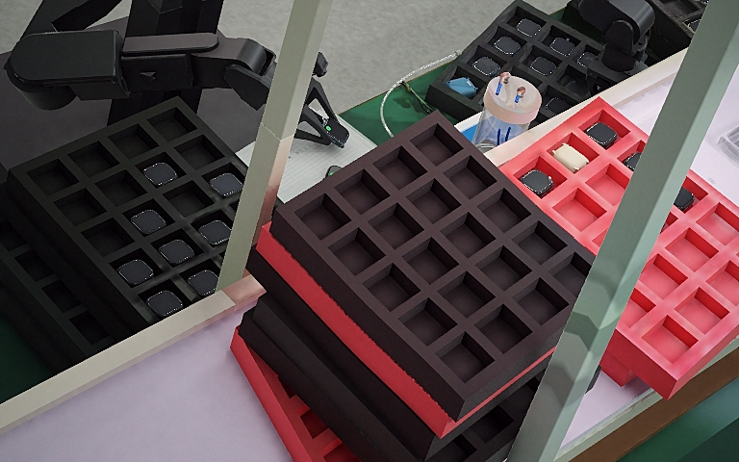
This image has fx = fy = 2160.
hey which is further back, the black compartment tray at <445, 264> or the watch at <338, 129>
The watch.
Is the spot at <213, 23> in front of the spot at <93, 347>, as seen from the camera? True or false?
False.
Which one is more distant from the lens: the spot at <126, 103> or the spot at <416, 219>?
The spot at <126, 103>.
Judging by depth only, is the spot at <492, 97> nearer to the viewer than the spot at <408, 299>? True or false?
False.
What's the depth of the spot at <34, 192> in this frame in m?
2.95 m.
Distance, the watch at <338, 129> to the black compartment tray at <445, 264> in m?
0.81 m.
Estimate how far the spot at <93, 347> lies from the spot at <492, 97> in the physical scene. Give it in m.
0.68 m.
